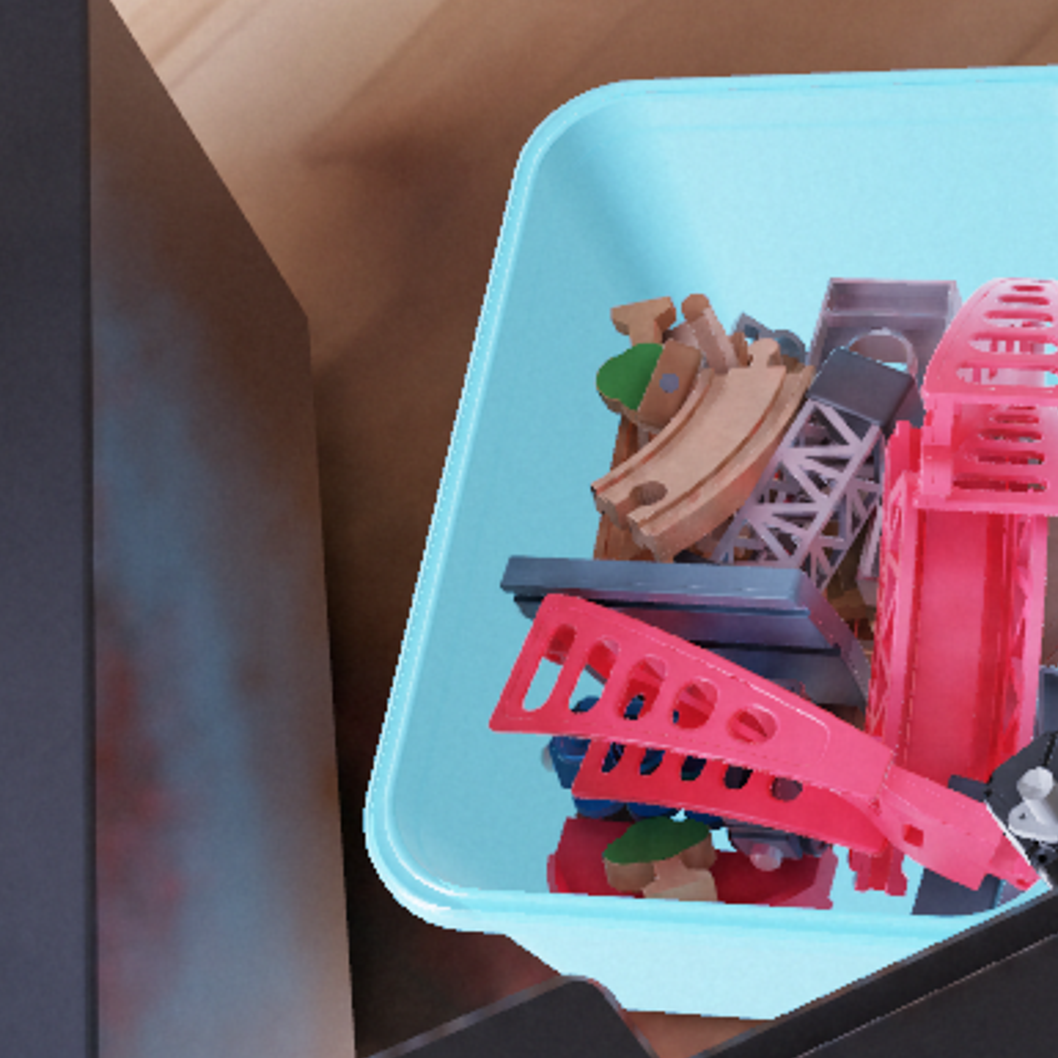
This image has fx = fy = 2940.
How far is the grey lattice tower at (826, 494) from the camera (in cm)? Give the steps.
Real span ~ 3.8 cm
Endpoints: (775, 455), (862, 522)
Span in the image = sqrt((862 - 775)**2 + (522 - 455)**2) = 110 px
Distance = focal length * real span / span in the image = 2940 * 3.8 / 110 = 101.6 cm
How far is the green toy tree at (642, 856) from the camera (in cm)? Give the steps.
Real span ~ 3.6 cm
Endpoints: (602, 854), (714, 861)
Span in the image = sqrt((714 - 602)**2 + (861 - 854)**2) = 112 px
Distance = focal length * real span / span in the image = 2940 * 3.6 / 112 = 94.5 cm
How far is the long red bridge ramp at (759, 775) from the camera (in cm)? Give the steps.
Real span ~ 16.1 cm
Endpoints: (514, 666), (983, 875)
Span in the image = sqrt((983 - 514)**2 + (875 - 666)**2) = 513 px
Distance = focal length * real span / span in the image = 2940 * 16.1 / 513 = 92.3 cm
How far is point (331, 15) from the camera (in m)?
1.272
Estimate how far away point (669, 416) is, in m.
1.001
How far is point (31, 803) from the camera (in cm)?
78.4
